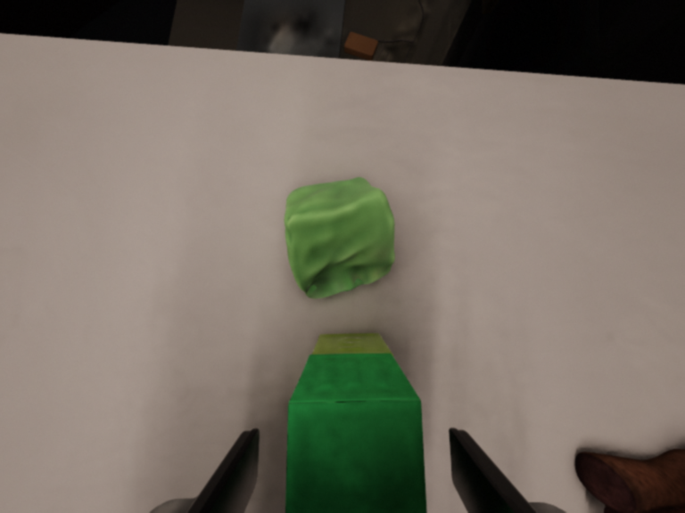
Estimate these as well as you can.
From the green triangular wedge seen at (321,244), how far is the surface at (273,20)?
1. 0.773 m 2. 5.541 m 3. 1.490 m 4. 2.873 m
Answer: 3.
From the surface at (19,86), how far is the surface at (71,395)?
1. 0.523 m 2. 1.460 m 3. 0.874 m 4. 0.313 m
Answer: 4.
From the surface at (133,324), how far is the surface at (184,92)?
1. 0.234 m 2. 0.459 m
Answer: 1.
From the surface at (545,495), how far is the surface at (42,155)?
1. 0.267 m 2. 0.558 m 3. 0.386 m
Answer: 2.
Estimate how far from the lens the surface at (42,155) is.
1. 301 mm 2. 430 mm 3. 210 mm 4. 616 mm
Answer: 3.
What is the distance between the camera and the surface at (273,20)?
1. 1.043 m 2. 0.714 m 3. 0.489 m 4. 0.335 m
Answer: 1.
